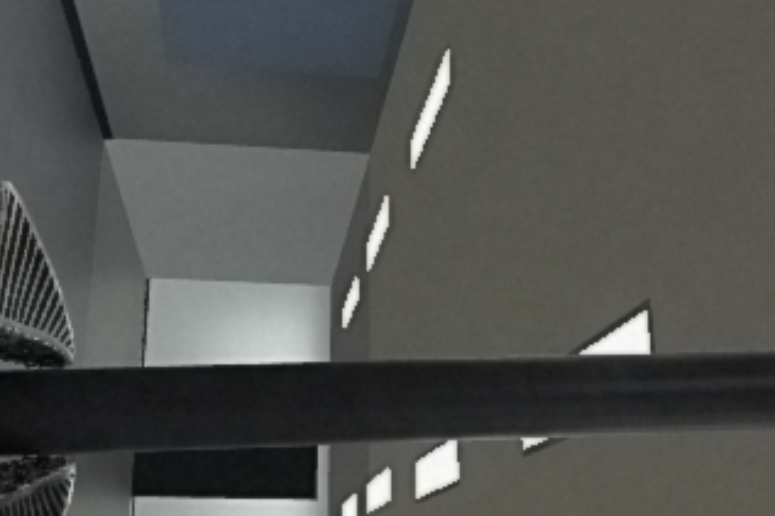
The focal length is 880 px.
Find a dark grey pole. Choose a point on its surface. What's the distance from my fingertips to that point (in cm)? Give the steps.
Where the fingertips would meet: pixel (47, 411), depth ≈ 20.3 cm
Dark grey pole: pixel (739, 375), depth ≈ 18.9 cm
Ahead = object depth - fingertip depth = 18.9 - 20.3 = -1.4 cm
Right of the fingertips ≈ 15.3 cm
Down from the fingertips ≈ -0.9 cm
Distance = √(ahead² + right² + down²) = √((-1.4)² + 15.3² + (-0.9)²) = 15.4 cm
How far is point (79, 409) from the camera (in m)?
0.18
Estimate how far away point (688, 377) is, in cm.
18.8
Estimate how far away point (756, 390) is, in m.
0.19
